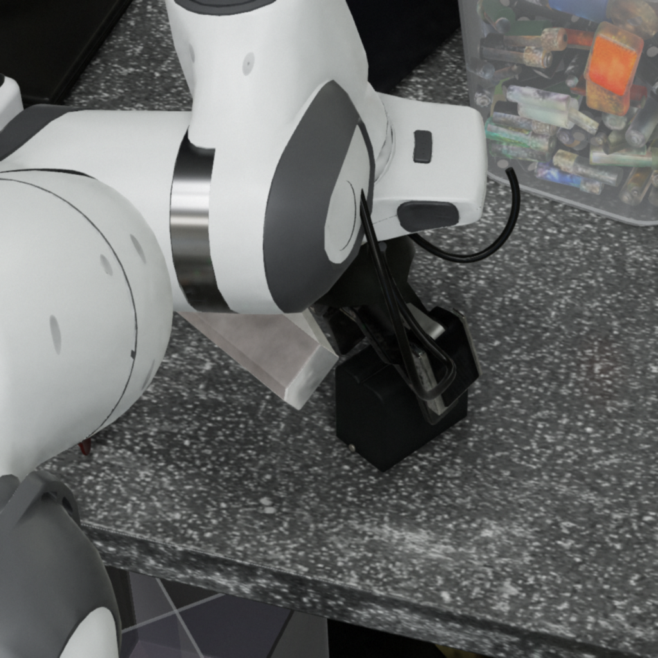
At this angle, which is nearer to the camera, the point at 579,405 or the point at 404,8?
the point at 579,405

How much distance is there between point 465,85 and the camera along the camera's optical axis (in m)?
1.741

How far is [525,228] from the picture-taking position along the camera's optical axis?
64.64 inches

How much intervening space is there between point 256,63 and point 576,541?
400mm

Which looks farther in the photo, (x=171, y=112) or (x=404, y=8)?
(x=404, y=8)

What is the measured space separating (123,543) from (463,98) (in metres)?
0.422

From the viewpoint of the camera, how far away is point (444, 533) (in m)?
1.473

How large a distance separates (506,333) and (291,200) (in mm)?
421

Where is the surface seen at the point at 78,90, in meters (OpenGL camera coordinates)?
(-0.170, 0.162, -1.758)

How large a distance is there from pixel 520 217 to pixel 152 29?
31.8cm

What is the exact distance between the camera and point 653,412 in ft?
5.014

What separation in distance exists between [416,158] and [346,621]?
30.1 centimetres

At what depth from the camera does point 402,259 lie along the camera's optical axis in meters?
1.373

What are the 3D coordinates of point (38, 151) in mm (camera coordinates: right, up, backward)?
(-136, 83, -1213)

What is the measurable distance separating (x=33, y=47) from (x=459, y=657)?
0.527 meters

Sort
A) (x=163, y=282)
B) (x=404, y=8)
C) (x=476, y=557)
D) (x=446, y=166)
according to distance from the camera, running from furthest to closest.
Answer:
(x=404, y=8) > (x=476, y=557) > (x=446, y=166) > (x=163, y=282)

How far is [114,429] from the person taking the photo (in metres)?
1.541

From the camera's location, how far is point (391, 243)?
1.358 m

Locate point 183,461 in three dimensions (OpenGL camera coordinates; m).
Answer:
(-0.085, -0.077, -1.521)

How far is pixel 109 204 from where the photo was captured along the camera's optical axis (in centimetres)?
99.6

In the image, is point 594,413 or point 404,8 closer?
point 594,413

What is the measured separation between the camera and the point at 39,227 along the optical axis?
942mm

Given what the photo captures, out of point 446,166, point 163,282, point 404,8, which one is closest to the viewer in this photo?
point 163,282
